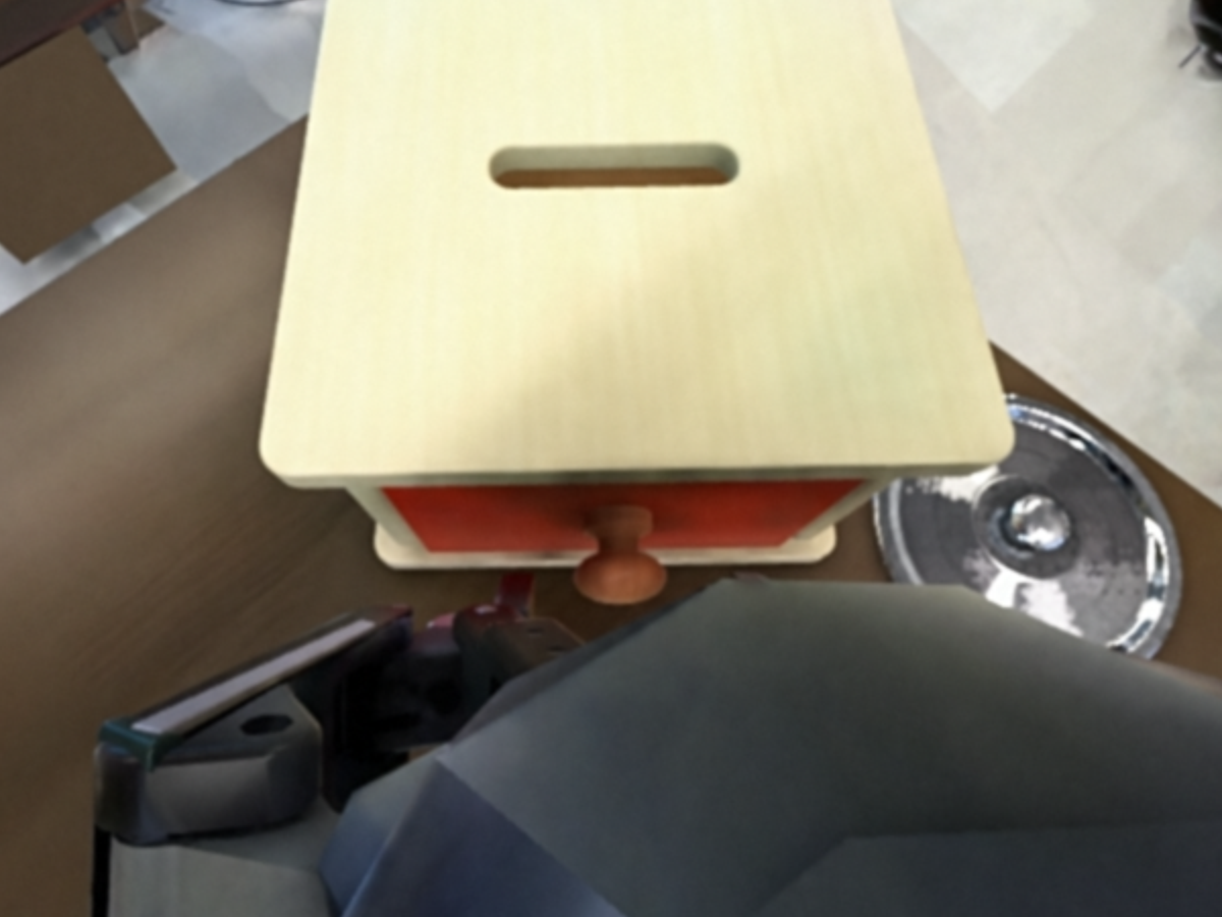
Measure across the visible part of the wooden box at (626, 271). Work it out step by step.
Actual size ≈ 14.7 cm
Edge pixels: (285, 277), (967, 267)
Apparent size = sqrt((967 - 285)^2 + (277 - 267)^2) = 682 px
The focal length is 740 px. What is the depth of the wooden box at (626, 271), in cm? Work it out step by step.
Distance = focal length * actual size / apparent size = 740 * 14.7 / 682 = 16.0 cm
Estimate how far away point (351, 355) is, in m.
0.151
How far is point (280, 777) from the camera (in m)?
0.078
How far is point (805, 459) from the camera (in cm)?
14.2
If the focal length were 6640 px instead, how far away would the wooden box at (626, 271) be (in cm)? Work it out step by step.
Distance = focal length * actual size / apparent size = 6640 * 14.7 / 682 = 143.1 cm
